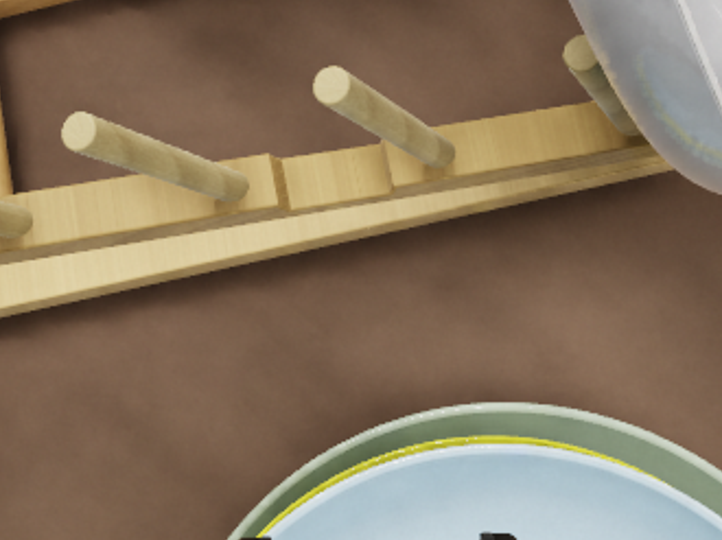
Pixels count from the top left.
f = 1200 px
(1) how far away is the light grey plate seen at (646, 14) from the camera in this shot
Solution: Roughly 21.3 cm.
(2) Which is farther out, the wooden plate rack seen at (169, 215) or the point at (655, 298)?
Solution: The point at (655, 298).
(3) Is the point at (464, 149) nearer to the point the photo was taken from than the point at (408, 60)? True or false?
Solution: True.
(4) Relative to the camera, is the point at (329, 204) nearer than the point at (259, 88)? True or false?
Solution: True.
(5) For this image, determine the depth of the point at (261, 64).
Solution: Roughly 39.1 cm.
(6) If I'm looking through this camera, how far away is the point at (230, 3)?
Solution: Roughly 39.6 cm.
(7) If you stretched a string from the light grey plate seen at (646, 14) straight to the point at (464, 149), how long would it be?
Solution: Roughly 11.5 cm.
